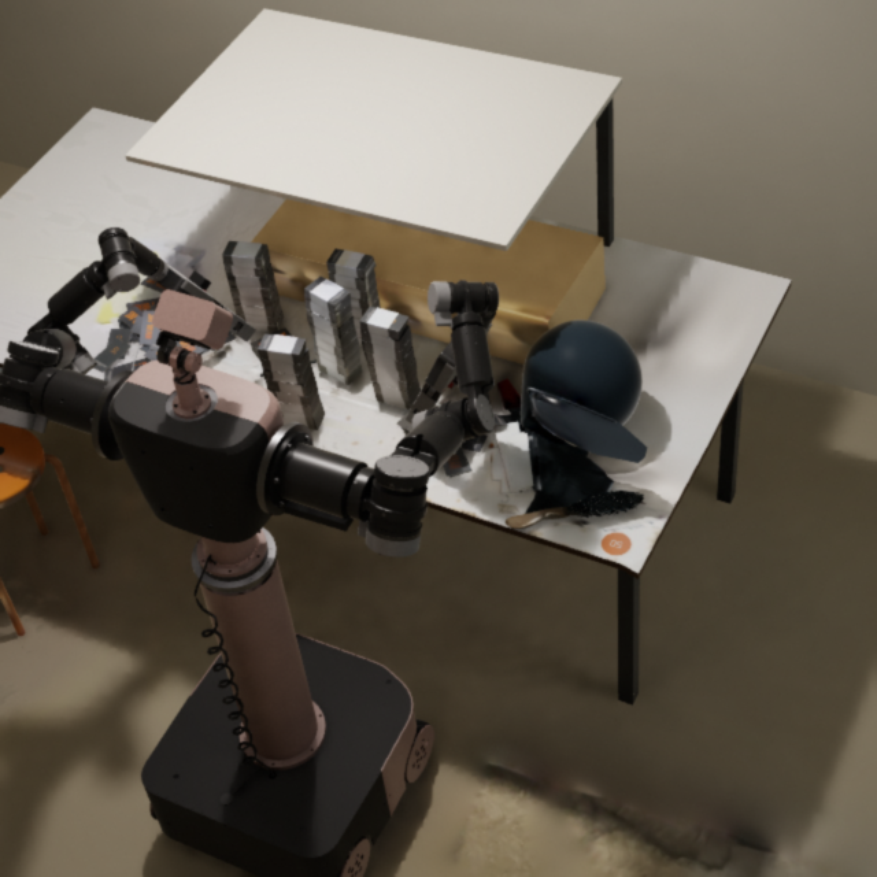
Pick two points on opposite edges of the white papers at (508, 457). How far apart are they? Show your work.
Actual size ≈ 8.4 cm
Opposite edges: (490, 460), (530, 455)
Apparent size = √((530 - 490)² + (460 - 455)²) = 40 px
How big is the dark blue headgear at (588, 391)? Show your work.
Actual size ≈ 24.3 cm
Opposite edges: (522, 391), (640, 391)
Apparent size = 640 - 522 = 118 px
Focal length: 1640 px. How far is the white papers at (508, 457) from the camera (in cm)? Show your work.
Depth = focal length · actual size / apparent size = 1640 · 8.4 / 40 = 344.4 cm
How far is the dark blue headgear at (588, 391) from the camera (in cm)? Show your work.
Depth = focal length · actual size / apparent size = 1640 · 24.3 / 118 = 337.7 cm
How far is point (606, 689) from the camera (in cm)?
391.0
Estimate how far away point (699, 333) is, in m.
3.65
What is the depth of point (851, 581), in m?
4.07
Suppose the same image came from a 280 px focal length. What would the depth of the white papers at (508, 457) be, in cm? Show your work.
Depth = focal length · actual size / apparent size = 280 · 8.4 / 40 = 58.8 cm
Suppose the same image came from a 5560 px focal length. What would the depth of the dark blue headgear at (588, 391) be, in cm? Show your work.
Depth = focal length · actual size / apparent size = 5560 · 24.3 / 118 = 1145.0 cm
